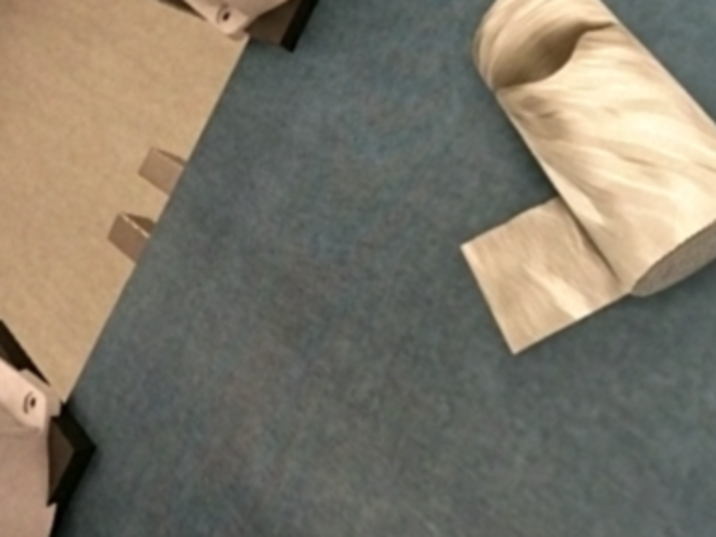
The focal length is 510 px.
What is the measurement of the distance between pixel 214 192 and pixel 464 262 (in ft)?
0.742

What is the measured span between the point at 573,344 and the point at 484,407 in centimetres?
5.8

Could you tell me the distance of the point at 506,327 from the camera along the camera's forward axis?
257 mm

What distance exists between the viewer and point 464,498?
26.1 cm

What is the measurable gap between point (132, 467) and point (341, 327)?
0.205 metres

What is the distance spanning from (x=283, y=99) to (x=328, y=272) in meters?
0.142

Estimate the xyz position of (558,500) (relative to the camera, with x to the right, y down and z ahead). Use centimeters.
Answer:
(9.5, 10.9, 22.9)

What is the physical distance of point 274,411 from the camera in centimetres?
35.5

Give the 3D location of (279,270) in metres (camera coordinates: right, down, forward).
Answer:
(-0.044, 0.000, 0.373)

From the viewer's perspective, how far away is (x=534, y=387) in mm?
244

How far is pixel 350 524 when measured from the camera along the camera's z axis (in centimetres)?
30.4

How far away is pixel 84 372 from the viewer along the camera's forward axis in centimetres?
49.5

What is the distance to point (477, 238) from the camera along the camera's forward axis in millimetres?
276

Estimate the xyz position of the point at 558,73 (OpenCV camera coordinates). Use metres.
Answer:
(0.082, -0.080, 0.192)

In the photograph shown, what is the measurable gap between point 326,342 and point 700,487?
22.0 cm

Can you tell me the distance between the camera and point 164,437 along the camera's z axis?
0.418 meters

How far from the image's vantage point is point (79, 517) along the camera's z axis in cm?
46.3
